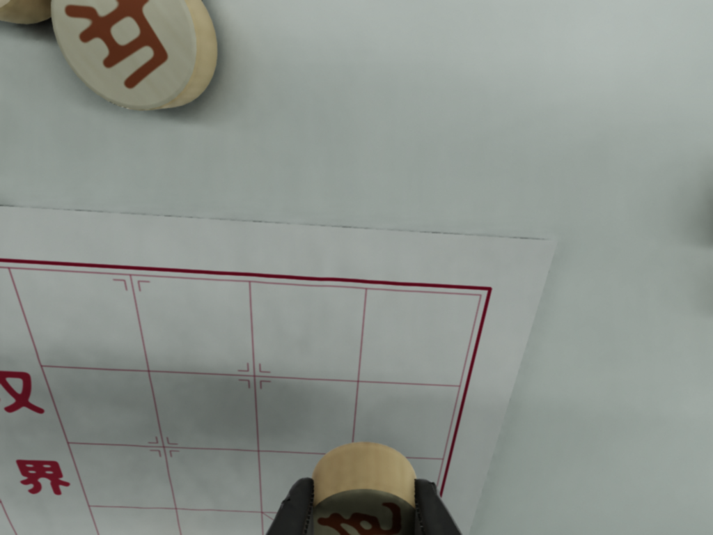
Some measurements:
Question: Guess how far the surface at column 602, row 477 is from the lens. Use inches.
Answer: 5.3 inches.

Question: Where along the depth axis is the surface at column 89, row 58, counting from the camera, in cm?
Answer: 6.9 centimeters.

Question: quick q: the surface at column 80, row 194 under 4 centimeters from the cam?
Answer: No.

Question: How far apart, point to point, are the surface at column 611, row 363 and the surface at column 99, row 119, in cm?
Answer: 14.7 centimeters.

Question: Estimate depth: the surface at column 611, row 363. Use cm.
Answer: 11.5 centimeters.

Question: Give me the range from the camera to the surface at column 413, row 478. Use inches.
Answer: 3.4 inches.

